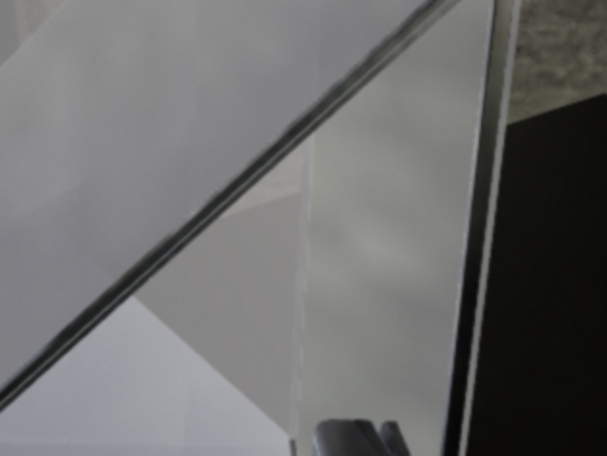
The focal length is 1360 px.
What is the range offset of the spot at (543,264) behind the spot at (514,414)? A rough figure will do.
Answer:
Taking the spot at (514,414) as the reference, the spot at (543,264) is farther away by 9 cm.
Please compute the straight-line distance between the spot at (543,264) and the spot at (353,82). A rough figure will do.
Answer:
The direct distance between the spot at (543,264) and the spot at (353,82) works out to 50 cm.
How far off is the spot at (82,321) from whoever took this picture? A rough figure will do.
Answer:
The camera sees the spot at (82,321) at a depth of 12 cm.
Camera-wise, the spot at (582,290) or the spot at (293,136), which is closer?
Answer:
Between the spot at (582,290) and the spot at (293,136), the one that comes first in depth is the spot at (293,136).
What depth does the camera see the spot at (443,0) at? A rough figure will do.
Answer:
The scene depth at the spot at (443,0) is 11 cm.
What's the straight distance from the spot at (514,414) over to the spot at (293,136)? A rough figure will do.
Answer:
Straight-line distance, the spot at (514,414) to the spot at (293,136): 41 cm.
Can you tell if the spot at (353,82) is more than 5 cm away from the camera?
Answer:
yes
